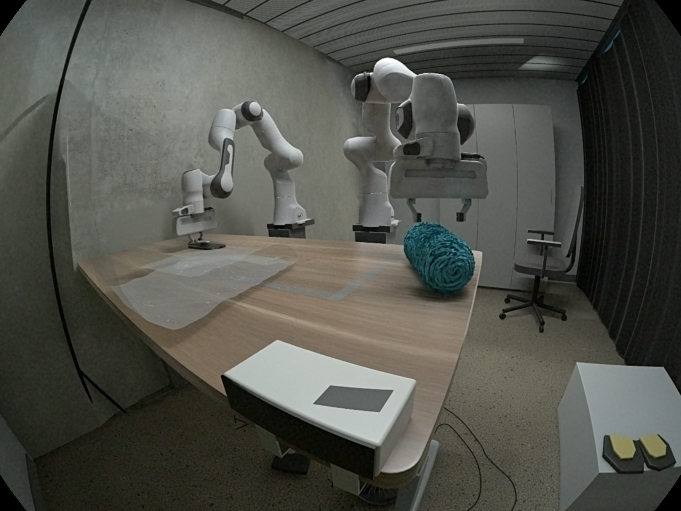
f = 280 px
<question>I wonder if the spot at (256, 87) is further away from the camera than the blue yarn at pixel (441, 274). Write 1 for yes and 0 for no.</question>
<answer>1</answer>
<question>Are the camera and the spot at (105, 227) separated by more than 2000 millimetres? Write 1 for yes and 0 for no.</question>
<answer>0</answer>
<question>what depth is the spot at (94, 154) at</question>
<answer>889 millimetres.</answer>
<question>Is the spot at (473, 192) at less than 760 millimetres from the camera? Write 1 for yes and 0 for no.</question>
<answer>1</answer>
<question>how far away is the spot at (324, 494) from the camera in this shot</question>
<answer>766 millimetres.</answer>
